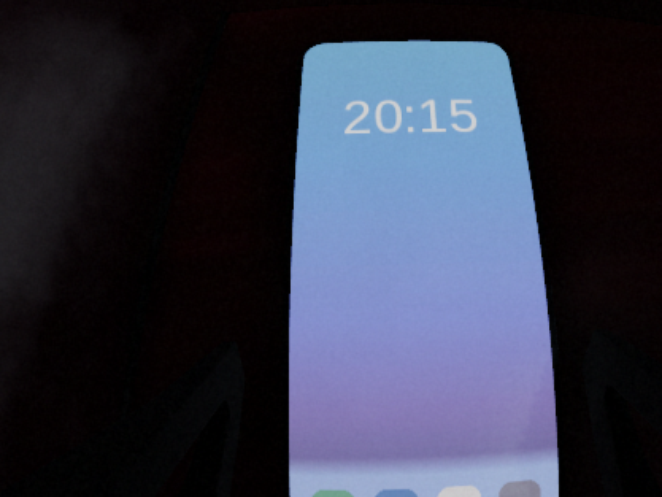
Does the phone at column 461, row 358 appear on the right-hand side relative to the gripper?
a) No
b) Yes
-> b
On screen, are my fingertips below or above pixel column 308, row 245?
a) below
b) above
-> a
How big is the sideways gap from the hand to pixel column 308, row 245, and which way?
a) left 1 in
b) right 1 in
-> a
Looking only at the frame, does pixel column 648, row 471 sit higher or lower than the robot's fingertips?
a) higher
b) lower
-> b
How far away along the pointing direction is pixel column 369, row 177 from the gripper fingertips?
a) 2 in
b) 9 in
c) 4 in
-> a
